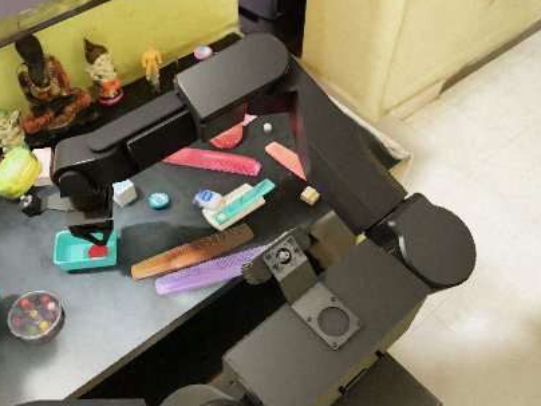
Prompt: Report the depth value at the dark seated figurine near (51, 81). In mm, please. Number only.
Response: 1054

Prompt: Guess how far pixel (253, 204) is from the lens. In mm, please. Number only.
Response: 1024

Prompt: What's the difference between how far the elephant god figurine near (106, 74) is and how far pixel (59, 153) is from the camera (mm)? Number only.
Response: 376

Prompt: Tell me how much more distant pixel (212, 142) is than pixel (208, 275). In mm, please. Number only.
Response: 185

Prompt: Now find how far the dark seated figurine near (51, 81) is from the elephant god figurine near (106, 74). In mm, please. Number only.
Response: 118

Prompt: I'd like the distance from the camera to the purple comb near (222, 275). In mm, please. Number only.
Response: 922

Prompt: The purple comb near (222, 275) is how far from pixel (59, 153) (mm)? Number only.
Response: 349

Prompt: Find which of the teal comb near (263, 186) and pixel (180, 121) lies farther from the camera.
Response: teal comb near (263, 186)

